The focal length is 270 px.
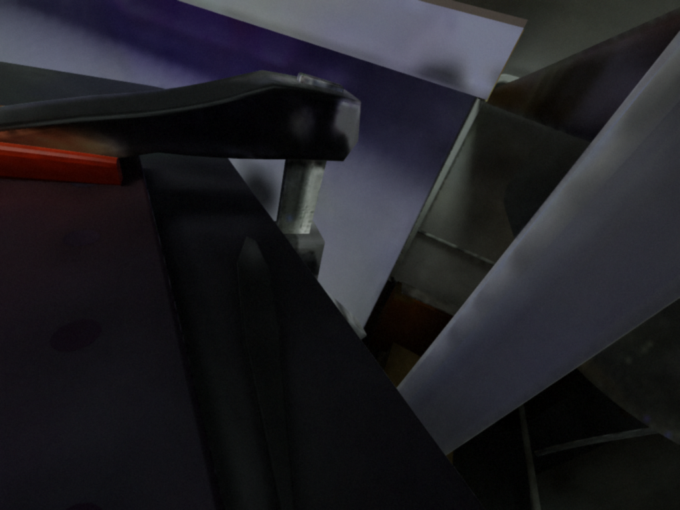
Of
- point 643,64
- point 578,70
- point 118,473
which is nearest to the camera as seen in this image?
point 118,473

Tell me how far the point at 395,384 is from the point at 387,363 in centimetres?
6.4

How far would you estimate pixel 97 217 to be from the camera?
0.201 ft

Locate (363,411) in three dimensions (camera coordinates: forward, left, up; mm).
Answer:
(55, -5, -32)

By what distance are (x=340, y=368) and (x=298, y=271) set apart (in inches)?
1.31

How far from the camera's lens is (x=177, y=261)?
7.4 centimetres

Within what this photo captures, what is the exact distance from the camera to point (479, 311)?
0.054 metres

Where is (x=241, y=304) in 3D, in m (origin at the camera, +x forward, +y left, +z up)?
(0.065, 0.024, -0.012)

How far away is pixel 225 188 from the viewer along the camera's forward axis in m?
0.112

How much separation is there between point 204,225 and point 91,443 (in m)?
0.068

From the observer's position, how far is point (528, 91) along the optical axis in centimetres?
15.3

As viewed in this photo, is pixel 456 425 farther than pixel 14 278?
Yes

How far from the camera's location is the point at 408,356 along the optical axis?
0.836m

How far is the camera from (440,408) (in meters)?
0.070

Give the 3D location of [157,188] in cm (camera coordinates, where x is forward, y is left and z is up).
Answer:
(9.9, 6.8, 2.4)

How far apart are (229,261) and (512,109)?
20.4cm

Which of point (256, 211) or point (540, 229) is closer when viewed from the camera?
point (540, 229)

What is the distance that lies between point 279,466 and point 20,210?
7.4 centimetres

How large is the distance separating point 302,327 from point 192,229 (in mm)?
50

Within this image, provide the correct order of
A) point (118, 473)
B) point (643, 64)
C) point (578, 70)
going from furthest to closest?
point (578, 70)
point (643, 64)
point (118, 473)

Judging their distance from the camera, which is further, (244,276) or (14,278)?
(244,276)

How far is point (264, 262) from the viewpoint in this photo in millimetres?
79

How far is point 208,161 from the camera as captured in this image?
127 mm
